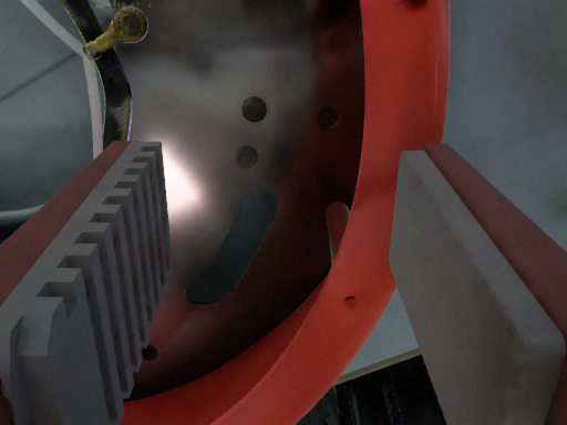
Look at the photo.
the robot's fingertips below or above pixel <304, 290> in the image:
Above.
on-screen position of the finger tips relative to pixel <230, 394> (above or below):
Above.
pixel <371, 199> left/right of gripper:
Right.
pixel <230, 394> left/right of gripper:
Left.
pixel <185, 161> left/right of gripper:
Left.
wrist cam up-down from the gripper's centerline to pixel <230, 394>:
Down: 8 centimeters.
